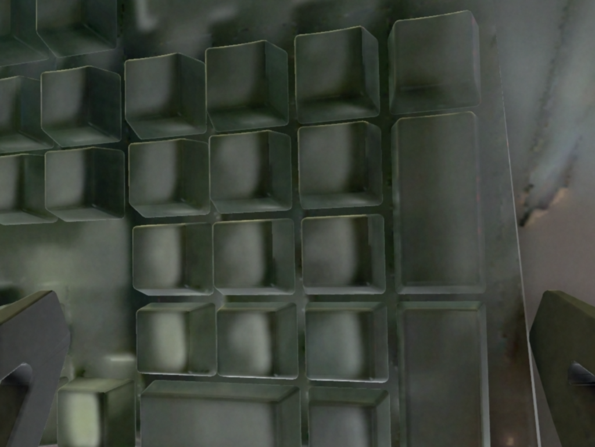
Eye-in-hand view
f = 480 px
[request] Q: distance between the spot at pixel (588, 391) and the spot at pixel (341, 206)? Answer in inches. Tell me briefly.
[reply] I get 2.3 inches.
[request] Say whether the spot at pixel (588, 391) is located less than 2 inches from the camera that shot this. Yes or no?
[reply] No
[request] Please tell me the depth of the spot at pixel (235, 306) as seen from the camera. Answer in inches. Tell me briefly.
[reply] 4.3 inches.
